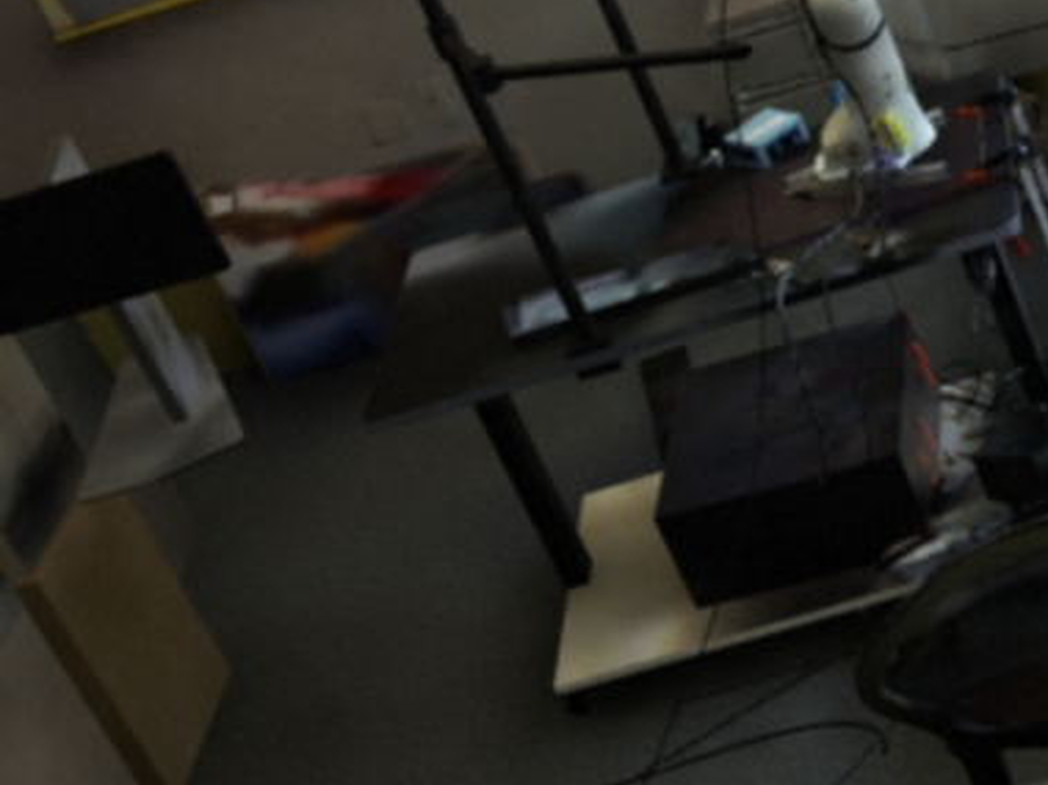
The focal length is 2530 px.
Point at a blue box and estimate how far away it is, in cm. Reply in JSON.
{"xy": [778, 136], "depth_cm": 471.2}
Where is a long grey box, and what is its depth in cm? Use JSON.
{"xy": [645, 291], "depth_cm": 438.7}
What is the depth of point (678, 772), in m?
4.50
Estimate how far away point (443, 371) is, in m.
4.46
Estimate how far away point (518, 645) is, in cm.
501.4
